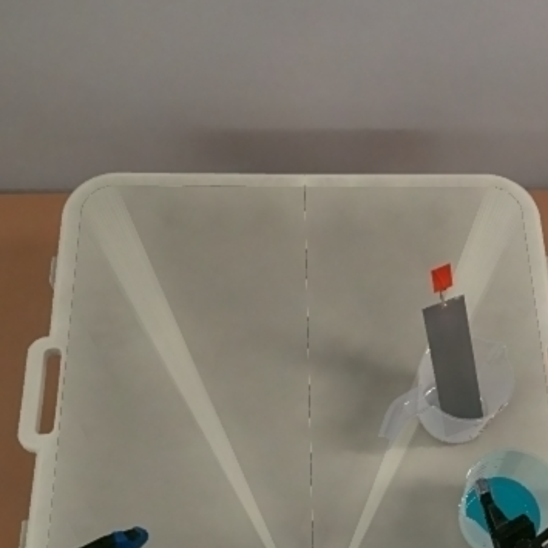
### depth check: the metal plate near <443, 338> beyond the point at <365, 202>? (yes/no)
no

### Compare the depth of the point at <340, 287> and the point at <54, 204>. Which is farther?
the point at <54, 204>

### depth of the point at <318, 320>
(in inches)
about 39.6 in

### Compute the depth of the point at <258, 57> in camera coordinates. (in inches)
about 46.0 in

